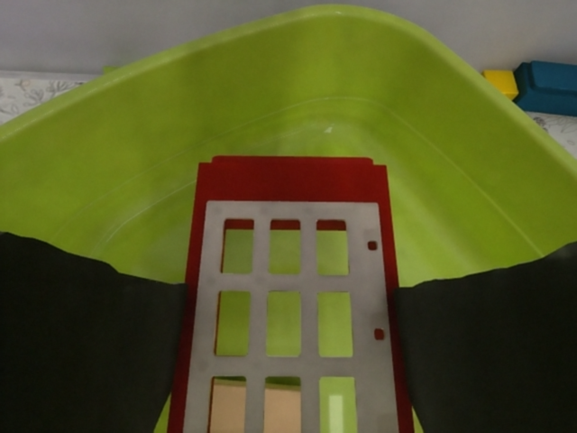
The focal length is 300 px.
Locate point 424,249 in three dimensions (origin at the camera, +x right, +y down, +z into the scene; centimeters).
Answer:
(9.1, 2.2, 20.2)

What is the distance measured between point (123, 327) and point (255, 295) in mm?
37

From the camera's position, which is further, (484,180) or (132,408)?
(484,180)

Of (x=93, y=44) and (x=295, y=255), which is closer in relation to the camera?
(x=295, y=255)

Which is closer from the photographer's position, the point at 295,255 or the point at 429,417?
the point at 429,417

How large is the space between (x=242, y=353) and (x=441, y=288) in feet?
0.477

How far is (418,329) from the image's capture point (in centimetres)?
7.3

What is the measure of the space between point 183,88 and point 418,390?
175 mm

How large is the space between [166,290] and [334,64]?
0.587 ft

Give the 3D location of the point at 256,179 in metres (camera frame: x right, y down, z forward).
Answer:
(-0.011, -0.012, 0.100)

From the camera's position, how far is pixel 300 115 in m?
0.223

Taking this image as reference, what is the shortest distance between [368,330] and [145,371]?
0.056 meters

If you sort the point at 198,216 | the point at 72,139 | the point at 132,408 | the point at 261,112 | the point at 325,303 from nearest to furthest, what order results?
the point at 132,408, the point at 198,216, the point at 72,139, the point at 325,303, the point at 261,112

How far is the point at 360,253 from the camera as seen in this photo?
9.0 centimetres

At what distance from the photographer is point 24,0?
0.215 meters

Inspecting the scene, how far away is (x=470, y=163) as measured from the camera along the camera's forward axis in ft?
0.575

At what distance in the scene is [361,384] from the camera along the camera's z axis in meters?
0.079

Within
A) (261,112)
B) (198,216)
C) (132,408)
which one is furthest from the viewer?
(261,112)

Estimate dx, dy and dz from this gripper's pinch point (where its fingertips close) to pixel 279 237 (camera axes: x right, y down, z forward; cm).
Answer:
(-0.7, -0.7, 10.5)

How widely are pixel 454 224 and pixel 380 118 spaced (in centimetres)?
8.8

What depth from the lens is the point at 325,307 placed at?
0.188m

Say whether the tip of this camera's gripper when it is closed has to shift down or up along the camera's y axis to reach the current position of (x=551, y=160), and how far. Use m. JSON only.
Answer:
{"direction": "up", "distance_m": 0.047}

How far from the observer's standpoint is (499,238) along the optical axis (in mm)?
180

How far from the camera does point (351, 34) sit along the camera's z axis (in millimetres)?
179

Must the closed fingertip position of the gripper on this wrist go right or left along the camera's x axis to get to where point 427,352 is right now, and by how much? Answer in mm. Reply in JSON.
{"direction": "right", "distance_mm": 31}

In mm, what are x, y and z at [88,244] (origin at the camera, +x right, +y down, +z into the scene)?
(-129, 18, 195)

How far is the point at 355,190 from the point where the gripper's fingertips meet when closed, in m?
0.036
